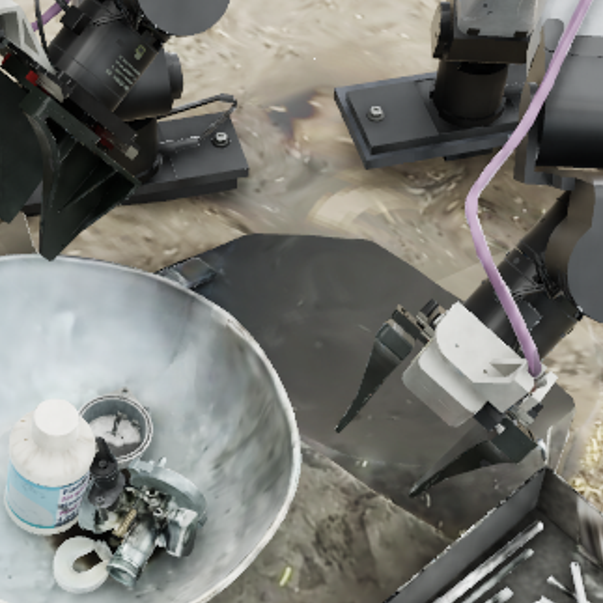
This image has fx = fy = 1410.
Query: Out of the point at (159, 568) and the point at (378, 286), which is closer in?
Result: The point at (159, 568).
Query: Out of the point at (351, 55) and the point at (465, 23), which is closer in?
Result: The point at (465, 23).
Query: What depth does the camera see the point at (182, 407) at?
Result: 1026 millimetres.
Query: please estimate depth for the point at (297, 394)
Result: 1098 millimetres.
